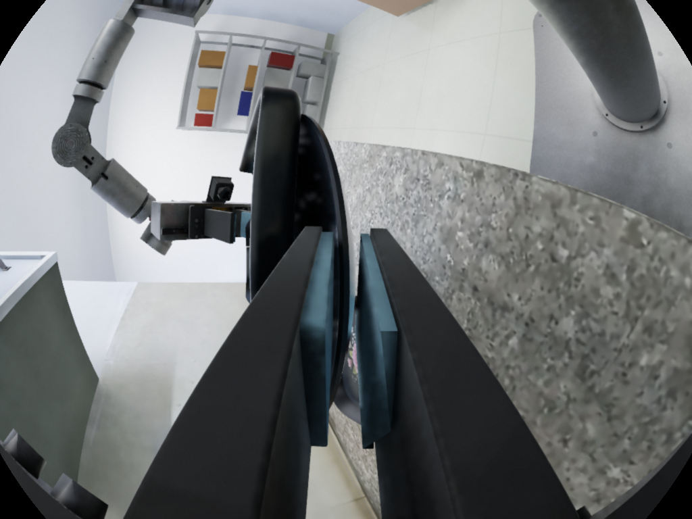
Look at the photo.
<question>I'd like the distance from the camera to pixel (562, 416). Write numbers in words.</question>
<answer>fourteen centimetres</answer>
<question>If I drew a straight line from the black plate @ (265, 230) to pixel (532, 128), how long would it be? Write numbers in words.</question>
<answer>one hundred twenty-six centimetres</answer>
<question>Find the distance between pixel (319, 133) and pixel (479, 230). Write numbers in words.</question>
<answer>twenty-one centimetres</answer>
<question>the depth at the black plate @ (265, 230)? Write numbers in words.</question>
<answer>nine centimetres</answer>
